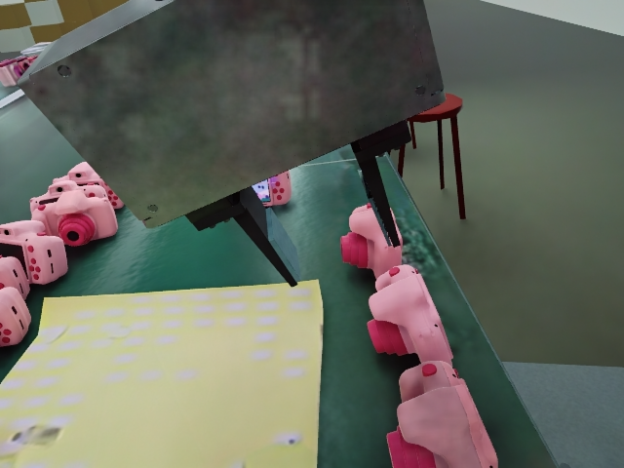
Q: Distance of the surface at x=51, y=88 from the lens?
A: around 18.0 cm
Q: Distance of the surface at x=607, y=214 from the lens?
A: around 186.8 cm
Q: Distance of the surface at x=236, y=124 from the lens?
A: around 20.0 cm
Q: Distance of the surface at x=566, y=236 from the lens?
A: around 177.0 cm
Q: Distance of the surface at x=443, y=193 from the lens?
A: around 215.3 cm
